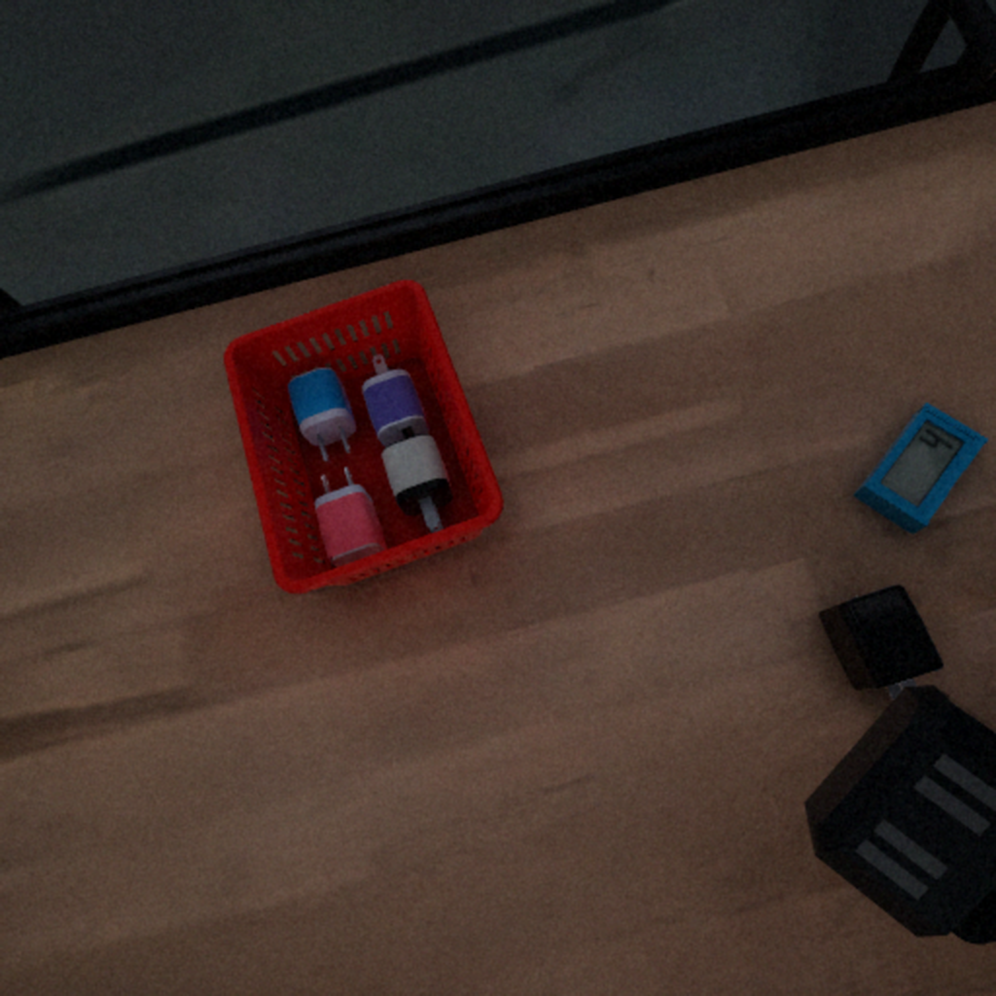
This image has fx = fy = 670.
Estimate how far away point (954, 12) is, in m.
0.40
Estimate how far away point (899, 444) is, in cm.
33.8
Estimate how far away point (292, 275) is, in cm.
41.8
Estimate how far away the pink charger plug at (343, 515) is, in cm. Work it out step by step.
Real size ≈ 2.8 cm
Edge pixels: (319, 524), (373, 506)
Size in pixels = √((373 − 319)² + (524 − 506)²) = 57 px
Distance = focal length × real size / size in pixels = 670 × 2.8 / 57 = 32.9 cm
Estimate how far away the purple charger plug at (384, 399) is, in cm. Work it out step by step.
Real size ≈ 2.7 cm
Edge pixels: (367, 405), (416, 389)
Size in pixels = √((416 − 367)² + (405 − 389)²) = 52 px
Distance = focal length × real size / size in pixels = 670 × 2.7 / 52 = 34.8 cm
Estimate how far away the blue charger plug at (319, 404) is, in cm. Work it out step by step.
Real size ≈ 4.0 cm
Edge pixels: (309, 371), (332, 441)
Size in pixels = √((332 − 309)² + (441 − 371)²) = 74 px
Distance = focal length × real size / size in pixels = 670 × 4.0 / 74 = 36.2 cm
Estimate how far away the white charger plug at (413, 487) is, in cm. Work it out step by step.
Real size ≈ 2.8 cm
Edge pixels: (394, 494), (447, 476)
Size in pixels = √((447 − 394)² + (494 − 476)²) = 56 px
Distance = focal length × real size / size in pixels = 670 × 2.8 / 56 = 33.5 cm
